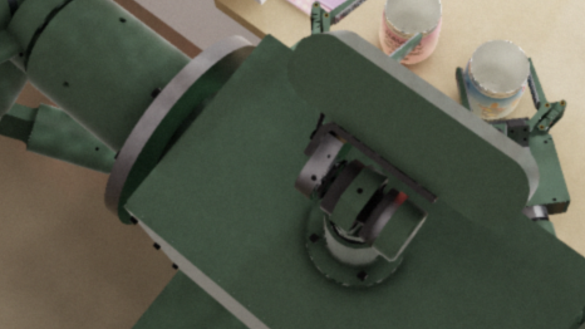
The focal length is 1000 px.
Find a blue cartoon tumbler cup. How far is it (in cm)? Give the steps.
Location: (492, 82)
Edges: (466, 79), (526, 79)
Size in pixels = 526 - 466 = 60 px
Real size ≈ 8.4 cm
Depth = focal length * real size / size in pixels = 1000 * 8.4 / 60 = 140.0 cm
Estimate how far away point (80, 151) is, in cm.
123.4
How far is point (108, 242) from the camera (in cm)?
194.7
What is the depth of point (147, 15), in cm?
212.1
